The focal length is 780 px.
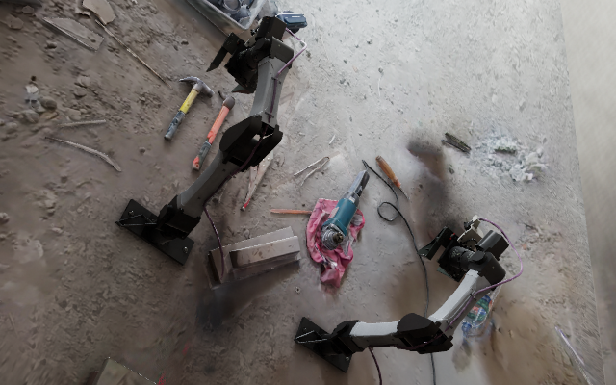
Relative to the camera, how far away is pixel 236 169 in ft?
6.03

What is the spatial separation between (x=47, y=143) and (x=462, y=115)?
5.485ft

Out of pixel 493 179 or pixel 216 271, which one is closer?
pixel 216 271

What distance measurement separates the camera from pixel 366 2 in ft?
9.21

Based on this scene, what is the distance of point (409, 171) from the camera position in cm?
274.3

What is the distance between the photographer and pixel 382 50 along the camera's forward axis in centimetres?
279.9

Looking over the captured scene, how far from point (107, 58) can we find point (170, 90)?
19.8 centimetres

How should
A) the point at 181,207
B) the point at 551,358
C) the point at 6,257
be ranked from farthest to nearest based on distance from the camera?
1. the point at 551,358
2. the point at 181,207
3. the point at 6,257

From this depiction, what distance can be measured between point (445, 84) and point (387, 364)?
1.13m

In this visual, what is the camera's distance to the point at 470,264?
2.04m

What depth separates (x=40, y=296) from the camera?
1807 mm

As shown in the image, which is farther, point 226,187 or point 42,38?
point 226,187

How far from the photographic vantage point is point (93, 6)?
6.789 feet

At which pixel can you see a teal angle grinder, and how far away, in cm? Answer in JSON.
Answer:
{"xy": [344, 206], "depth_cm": 241.5}

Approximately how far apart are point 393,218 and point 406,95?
19.47 inches

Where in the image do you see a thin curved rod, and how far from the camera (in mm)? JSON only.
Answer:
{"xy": [114, 164], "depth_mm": 2000}

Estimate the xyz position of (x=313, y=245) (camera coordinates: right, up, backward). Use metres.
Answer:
(0.016, -0.161, -2.347)

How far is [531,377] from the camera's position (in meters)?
2.90

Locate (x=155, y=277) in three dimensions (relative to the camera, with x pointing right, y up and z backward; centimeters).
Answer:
(-39.2, -21.9, -200.4)

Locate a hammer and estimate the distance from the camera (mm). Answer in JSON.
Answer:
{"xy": [223, 114], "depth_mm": 2258}
